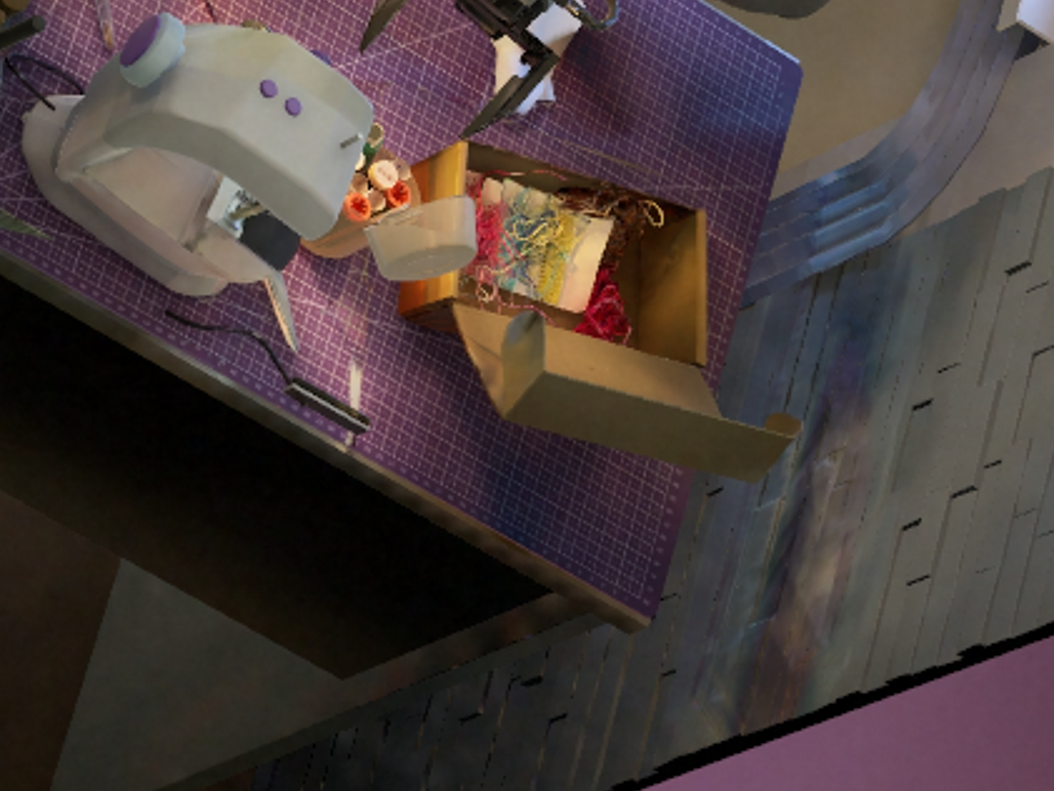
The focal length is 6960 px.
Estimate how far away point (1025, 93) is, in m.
4.872
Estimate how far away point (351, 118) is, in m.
4.370
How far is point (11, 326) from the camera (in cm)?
457.0
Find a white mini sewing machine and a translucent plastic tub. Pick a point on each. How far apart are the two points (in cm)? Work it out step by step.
White mini sewing machine: at (206, 171), depth ~ 445.8 cm
Translucent plastic tub: at (419, 231), depth ~ 446.0 cm
Offset across the image ~ 14.2 cm
Depth offset = 446.0 - 445.8 = 0.2 cm
Total distance = sqrt(offset across the image**2 + depth offset**2) = sqrt(14.2**2 + 0.2**2) = 14.2 cm
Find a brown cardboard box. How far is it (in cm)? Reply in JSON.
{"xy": [604, 384], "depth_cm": 456.2}
